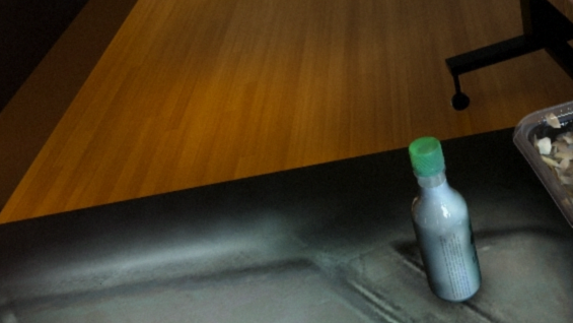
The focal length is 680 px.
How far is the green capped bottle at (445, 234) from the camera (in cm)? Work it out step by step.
Real span: about 4.7 cm
Endpoints: (416, 241), (471, 228)
Span in pixels = sqrt((471 - 416)^2 + (241 - 228)^2) = 57 px
Distance from the camera = focal length * real span / span in pixels = 680 * 4.7 / 57 = 56.1 cm
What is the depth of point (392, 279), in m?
0.663
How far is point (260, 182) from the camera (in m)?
0.861
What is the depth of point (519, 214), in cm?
67.8
